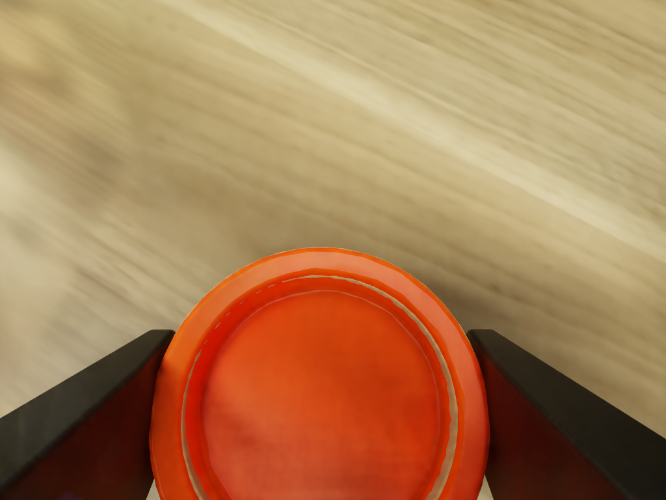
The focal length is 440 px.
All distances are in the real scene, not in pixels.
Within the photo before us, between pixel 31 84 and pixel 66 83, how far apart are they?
0.01 metres

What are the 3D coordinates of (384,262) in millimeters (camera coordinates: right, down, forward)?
(8, 2, 71)

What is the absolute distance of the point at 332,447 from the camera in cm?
6.9

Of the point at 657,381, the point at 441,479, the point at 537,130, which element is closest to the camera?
the point at 441,479

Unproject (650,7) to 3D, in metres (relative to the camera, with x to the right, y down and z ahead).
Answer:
(0.123, -0.094, 0.172)

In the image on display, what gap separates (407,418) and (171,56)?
0.15 meters

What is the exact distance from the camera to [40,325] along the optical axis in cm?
13.8

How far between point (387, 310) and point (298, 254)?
0.02m

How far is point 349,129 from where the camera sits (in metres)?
0.16

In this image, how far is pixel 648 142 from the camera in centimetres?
15.5

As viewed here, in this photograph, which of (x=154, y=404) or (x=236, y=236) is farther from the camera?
(x=236, y=236)

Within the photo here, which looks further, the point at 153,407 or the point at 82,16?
the point at 82,16

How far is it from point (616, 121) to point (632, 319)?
7.0 centimetres

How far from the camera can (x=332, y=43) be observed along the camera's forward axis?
6.57 inches

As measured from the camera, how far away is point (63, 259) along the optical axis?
14.4 centimetres

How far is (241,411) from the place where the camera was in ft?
0.23

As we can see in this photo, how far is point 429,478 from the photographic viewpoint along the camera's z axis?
6.8 cm
